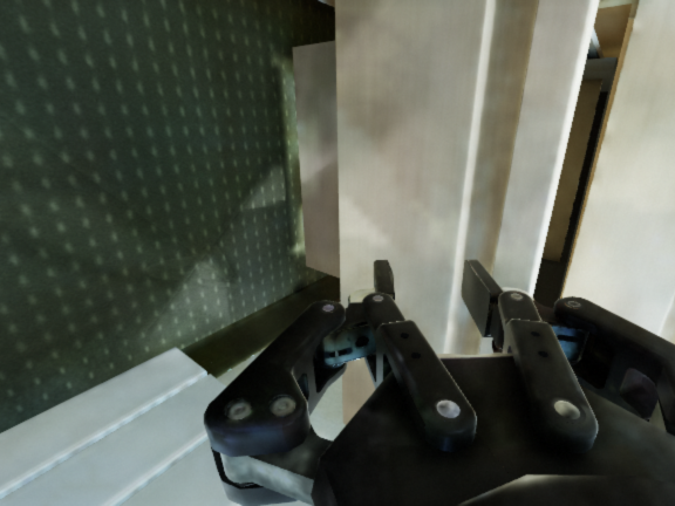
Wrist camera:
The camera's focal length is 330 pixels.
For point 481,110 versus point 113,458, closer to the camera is point 481,110.
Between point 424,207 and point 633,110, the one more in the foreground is point 424,207.
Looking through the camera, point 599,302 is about 35 centimetres away.
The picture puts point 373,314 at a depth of 11 centimetres.
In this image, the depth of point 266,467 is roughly 8 centimetres.
